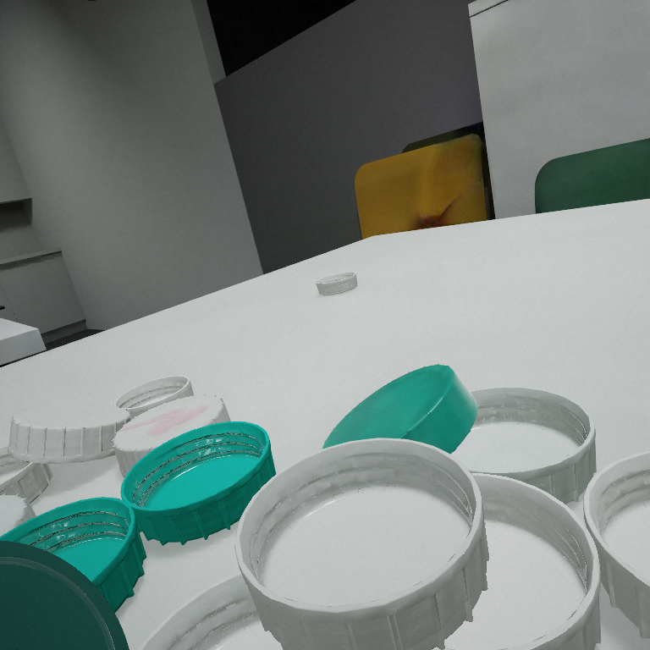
**The green cap seen at [169, 477]: less than 7 centimeters from camera? True or false?**
false

**how far away is the spot at pixel [614, 151] from the camera in this shot**
92.9 centimeters

**I'd like the distance from the camera to the white cap seen at [391, 530].**
8.4 centimeters

**I need the depth offset of the spot at pixel [616, 200] relative to the spot at pixel [395, 382], please.**
80.7 centimeters

**Report the point-to-point distance between the green cap seen at [169, 477] and the spot at pixel [587, 205].**
106.4 centimeters

**Which is the more faraway one, the spot at pixel [587, 205] or the spot at pixel [379, 424]?**
the spot at pixel [587, 205]

**The spot at pixel [630, 157] is how far from the white cap seen at [391, 530]?**
107.8 centimeters

